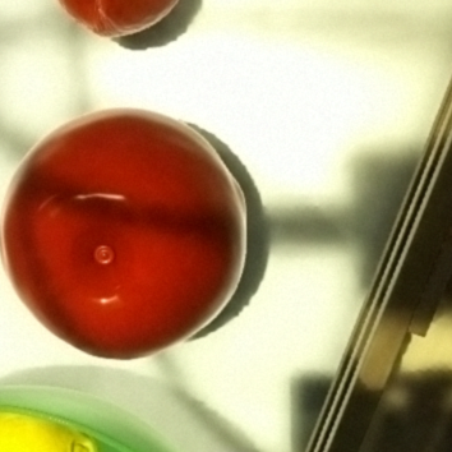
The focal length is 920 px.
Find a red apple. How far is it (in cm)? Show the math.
Pixel: (132, 221)
Opposite edges: (52, 131), (193, 334)
Size in the image = sqrt((193 - 52)^2 + (334 - 131)^2) = 247 px
True size ≈ 6.9 cm
Distance = focal length * true size / size in the image = 920 * 6.9 / 247 = 25.7 cm
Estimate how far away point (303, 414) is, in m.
0.335
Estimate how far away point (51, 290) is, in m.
0.252
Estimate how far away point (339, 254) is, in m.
0.317
